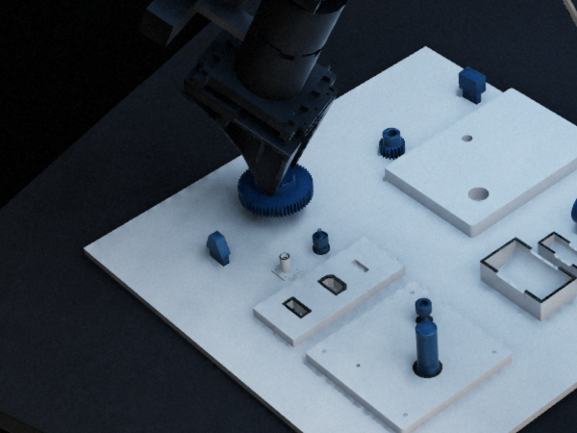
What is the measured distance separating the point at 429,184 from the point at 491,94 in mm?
146

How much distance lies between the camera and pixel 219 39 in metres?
1.429

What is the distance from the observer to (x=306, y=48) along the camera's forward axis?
1356 mm

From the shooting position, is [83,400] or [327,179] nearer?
[83,400]

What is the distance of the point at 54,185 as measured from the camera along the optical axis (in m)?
1.578

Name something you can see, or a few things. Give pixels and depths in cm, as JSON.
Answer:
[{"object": "blue peg", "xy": [431, 364], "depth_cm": 134.3}, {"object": "small blue stepped cylinder", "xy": [322, 244], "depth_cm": 146.5}, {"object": "small blue upright block", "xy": [223, 250], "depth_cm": 146.2}]

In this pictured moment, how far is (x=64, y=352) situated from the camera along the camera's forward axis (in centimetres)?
142.2

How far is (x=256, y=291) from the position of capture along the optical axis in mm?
1446

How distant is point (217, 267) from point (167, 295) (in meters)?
0.049

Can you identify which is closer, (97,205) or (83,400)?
(83,400)

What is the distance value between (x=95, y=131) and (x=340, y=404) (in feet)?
1.351

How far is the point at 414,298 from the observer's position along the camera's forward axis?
1412mm

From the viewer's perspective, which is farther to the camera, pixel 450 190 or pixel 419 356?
pixel 450 190

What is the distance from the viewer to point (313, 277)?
56.69 inches

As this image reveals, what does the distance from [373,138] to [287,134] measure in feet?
0.638

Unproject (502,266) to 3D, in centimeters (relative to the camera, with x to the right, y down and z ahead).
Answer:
(16.9, 3.9, 144.2)

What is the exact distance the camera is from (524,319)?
1.397 metres

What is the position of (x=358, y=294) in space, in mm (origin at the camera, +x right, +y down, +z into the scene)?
(54, 61, 1421)
